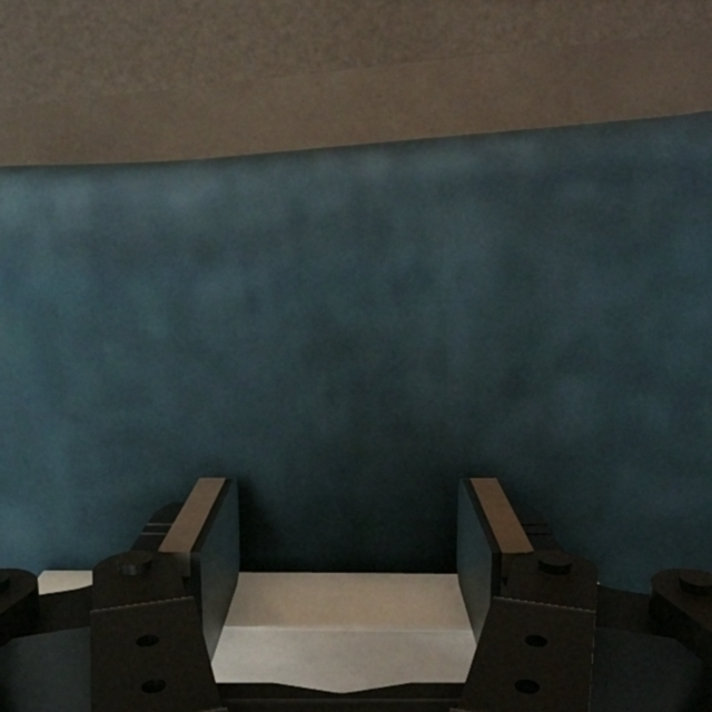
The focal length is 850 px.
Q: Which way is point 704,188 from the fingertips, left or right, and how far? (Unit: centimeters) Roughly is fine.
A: Maybe 7 cm right.
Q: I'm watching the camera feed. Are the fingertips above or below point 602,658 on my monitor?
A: In the picture, the fingertips are above point 602,658.
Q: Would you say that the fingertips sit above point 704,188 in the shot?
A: No.
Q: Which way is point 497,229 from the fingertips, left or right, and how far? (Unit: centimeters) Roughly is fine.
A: Maybe 3 cm right.
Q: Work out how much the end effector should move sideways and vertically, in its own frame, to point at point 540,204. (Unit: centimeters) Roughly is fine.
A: Go 4 cm right and 6 cm up.
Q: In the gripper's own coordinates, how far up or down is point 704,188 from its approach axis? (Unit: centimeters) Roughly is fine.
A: The gripper should go 7 cm up.
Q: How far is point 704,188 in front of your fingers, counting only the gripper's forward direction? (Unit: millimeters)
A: About 7 mm.
